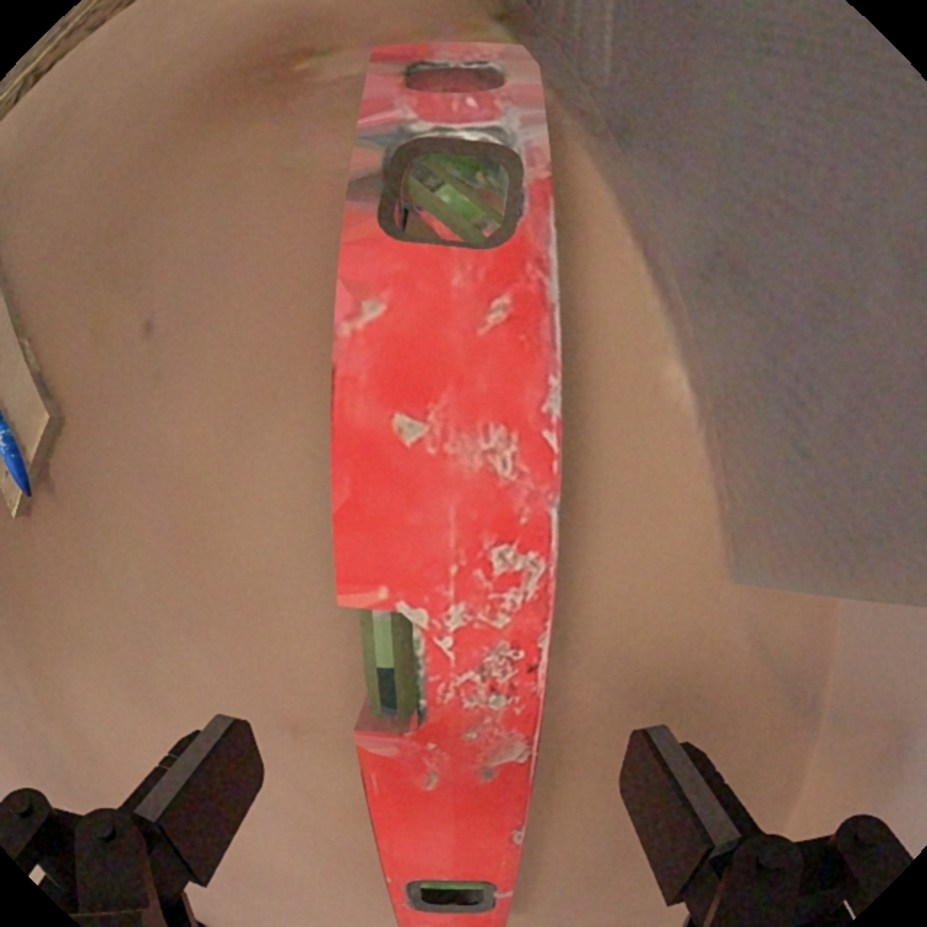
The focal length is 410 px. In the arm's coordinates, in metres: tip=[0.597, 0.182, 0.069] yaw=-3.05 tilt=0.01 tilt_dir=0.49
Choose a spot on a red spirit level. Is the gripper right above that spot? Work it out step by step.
Red spirit level: pixel (487, 377)
Going straight down, the gripper lands at: (443, 684)
Error right in the picture ≈ 0.011 m
Error up in the picture ≈ 0.086 m
Picture right, in the arm's axes = (cos(yaw), sin(yaw)) = (cos(-3.05), sin(-3.05)) = (-0.996, -0.091)
Picture up, in the arm's axes = (-sin(yaw), cos(yaw)) = (0.091, -0.996)
Move = error right * picture right + error up * picture up = 0.011 * (-0.996, -0.091) + 0.086 * (0.091, -0.996) = (-0.003, -0.087) m
Target = tip + move = (0.597, 0.182) + (-0.003, -0.087) = (0.594, 0.095) m
Length of the move = sqrt((-0.003)^2 + (-0.087)^2) = 0.087 m
Lined up (within 0.02 m)? 0.087 >= 0.02, so no
